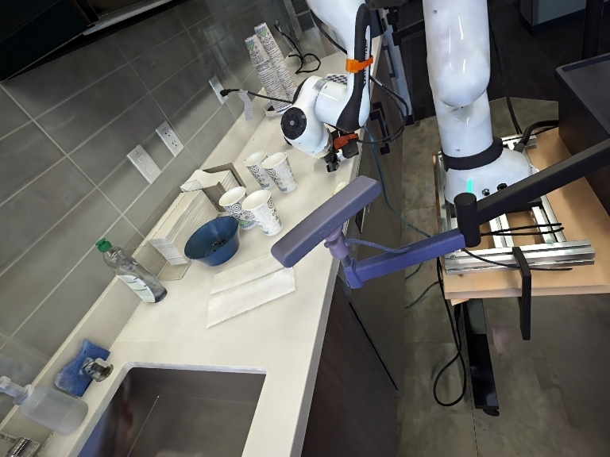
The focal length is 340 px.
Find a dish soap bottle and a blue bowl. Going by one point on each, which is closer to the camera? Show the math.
Dish soap bottle: at (144, 283), depth ≈ 90.5 cm
Blue bowl: at (228, 228), depth ≈ 104.2 cm
Comparison: 90.5 < 104.2
Closer to the camera: dish soap bottle
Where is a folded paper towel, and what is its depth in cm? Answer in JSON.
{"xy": [275, 278], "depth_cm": 83.4}
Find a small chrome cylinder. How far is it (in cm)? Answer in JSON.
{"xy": [97, 366], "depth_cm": 79.1}
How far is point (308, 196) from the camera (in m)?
1.061
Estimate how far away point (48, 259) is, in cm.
80.2
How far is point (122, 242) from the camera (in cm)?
98.3
